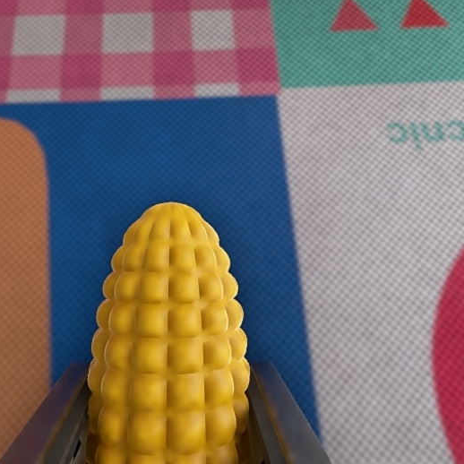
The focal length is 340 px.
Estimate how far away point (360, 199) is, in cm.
9.7
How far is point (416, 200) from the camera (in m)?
0.10
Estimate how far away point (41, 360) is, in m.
0.09
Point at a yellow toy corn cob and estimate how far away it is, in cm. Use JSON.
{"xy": [185, 404], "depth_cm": 4.6}
